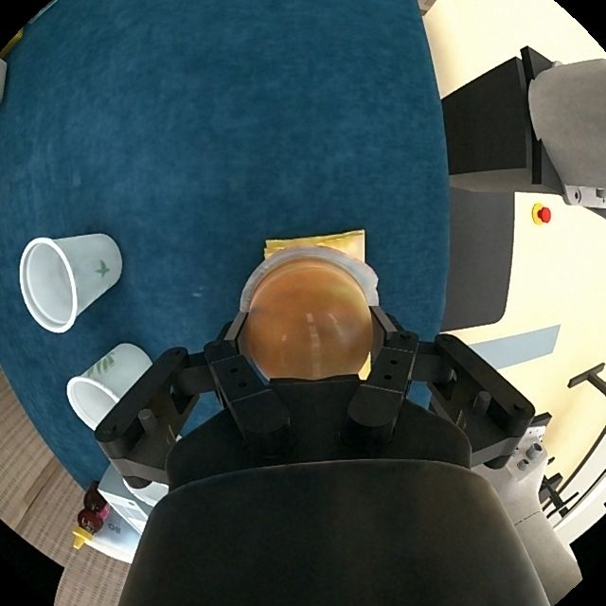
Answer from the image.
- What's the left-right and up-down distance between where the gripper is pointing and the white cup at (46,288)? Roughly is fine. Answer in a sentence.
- Along its own axes, the gripper should go toward the white cup at (46,288) by 22 cm to the left and 2 cm up.
